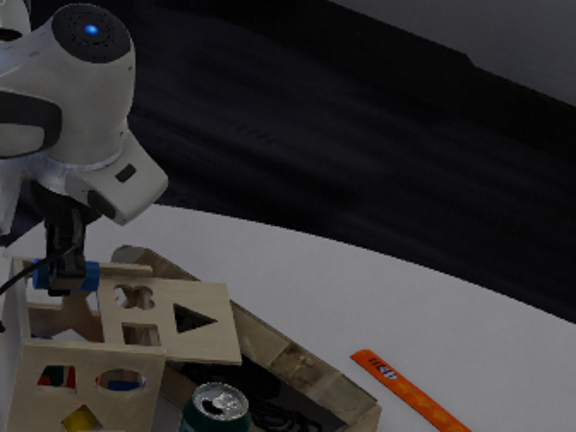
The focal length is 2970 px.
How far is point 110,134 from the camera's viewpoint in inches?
102.76

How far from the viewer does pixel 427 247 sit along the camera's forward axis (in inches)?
181.93

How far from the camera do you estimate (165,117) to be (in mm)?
4782

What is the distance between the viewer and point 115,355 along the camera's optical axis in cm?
278.3

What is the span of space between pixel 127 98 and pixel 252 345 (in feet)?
1.243

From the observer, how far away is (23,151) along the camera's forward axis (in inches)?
101.44

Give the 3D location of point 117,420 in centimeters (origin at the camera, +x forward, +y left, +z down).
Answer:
(283.0, 16.3, 19.5)

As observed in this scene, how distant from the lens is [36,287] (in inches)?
110.44

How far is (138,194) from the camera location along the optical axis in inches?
103.88

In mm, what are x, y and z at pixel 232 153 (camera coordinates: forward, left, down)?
(4733, 89, -100)

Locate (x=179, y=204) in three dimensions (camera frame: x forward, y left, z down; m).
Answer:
(4.586, 0.168, -0.017)

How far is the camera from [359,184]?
4.730 metres

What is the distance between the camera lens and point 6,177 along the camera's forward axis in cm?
265.6
